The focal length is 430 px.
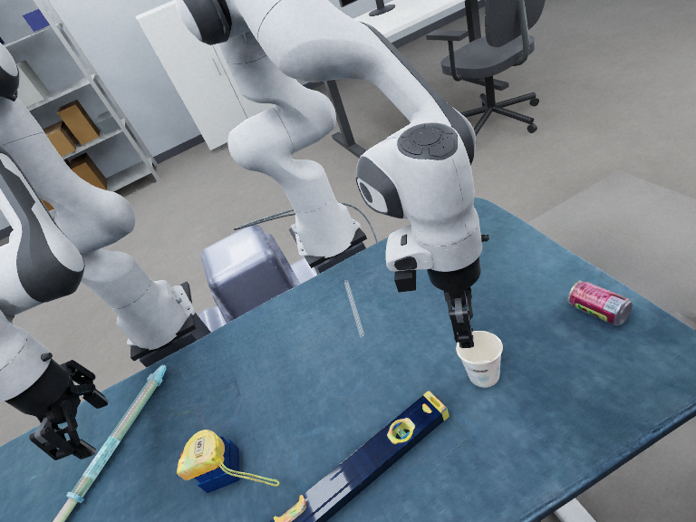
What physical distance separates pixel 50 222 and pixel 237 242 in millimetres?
660

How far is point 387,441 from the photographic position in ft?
2.285

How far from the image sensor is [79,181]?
0.876m

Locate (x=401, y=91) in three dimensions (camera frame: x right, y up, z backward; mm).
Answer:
(76, 238, -605)

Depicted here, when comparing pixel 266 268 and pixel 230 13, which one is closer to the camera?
pixel 230 13

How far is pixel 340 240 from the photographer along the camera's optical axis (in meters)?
1.119

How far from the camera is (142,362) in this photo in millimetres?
1073

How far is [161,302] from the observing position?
3.458ft

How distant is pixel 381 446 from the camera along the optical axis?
2.275 feet

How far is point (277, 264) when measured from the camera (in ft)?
4.044

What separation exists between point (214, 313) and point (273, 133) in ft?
3.178

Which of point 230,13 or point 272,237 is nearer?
point 230,13

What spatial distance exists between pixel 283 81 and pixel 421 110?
367 mm

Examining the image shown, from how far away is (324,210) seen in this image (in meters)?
1.064

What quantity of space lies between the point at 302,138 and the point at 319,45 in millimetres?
395

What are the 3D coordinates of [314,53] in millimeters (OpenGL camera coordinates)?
(-44, 273, -564)

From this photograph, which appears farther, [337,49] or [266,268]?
[266,268]

